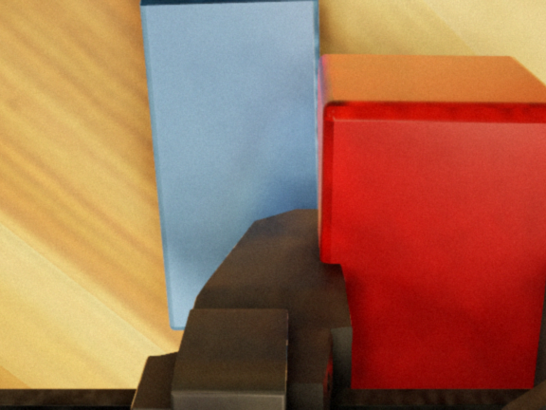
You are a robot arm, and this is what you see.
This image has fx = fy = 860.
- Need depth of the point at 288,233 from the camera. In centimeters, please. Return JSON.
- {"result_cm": 11.5}
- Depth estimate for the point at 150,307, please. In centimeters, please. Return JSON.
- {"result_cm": 19.0}
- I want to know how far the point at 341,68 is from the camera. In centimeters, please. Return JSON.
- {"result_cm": 11.5}
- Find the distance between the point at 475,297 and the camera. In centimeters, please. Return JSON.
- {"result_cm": 10.6}
